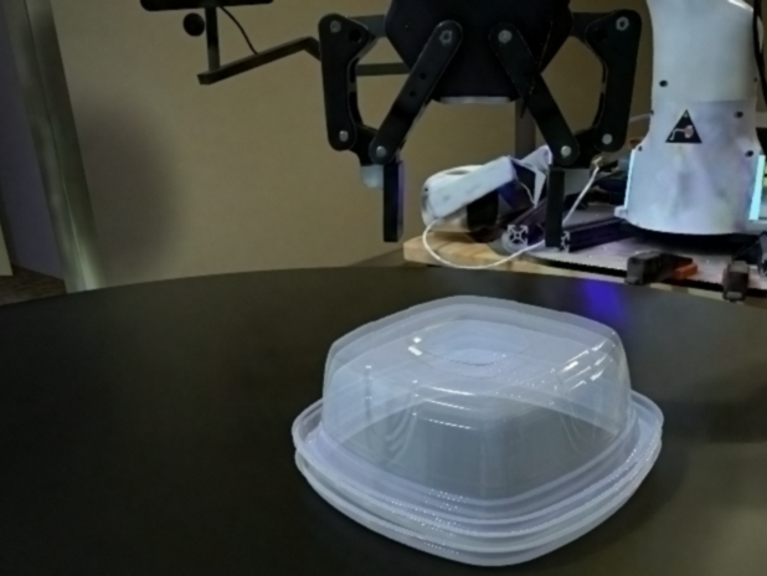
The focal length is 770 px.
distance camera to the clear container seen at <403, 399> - 354 mm
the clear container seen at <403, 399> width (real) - 169 mm
